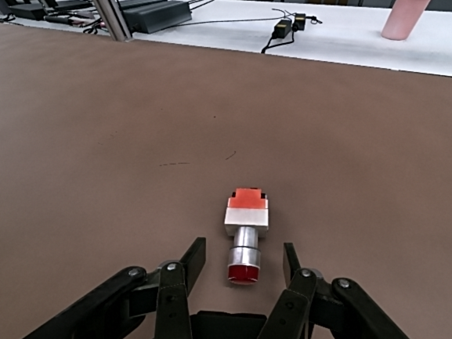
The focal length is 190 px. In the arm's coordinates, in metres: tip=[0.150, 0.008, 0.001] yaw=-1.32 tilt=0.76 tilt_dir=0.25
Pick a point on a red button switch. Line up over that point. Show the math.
Red button switch: pixel (254, 207)
Spot straight below the gripper: (246, 254)
Error right in the picture ≈ 0.005 m
Error up in the picture ≈ 0.035 m
Picture right, in the arm's axes = (cos(yaw), sin(yaw)) = (cos(-1.32), sin(-1.32)) = (0.248, -0.969)
Picture up, in the arm's axes = (-sin(yaw), cos(yaw)) = (0.969, 0.248)
Move = error right · picture right + error up · picture up = 0.005 · (0.248, -0.969) + 0.035 · (0.969, 0.248) = (0.035, 0.004) m
Target = tip + move = (0.150, 0.008) + (0.035, 0.004) = (0.185, 0.012) m
Distance to move = √(0.035² + 0.004²) = 0.035 m
Lined up before the move (within 0.02 m)? 0.035 ≥ 0.02, so no
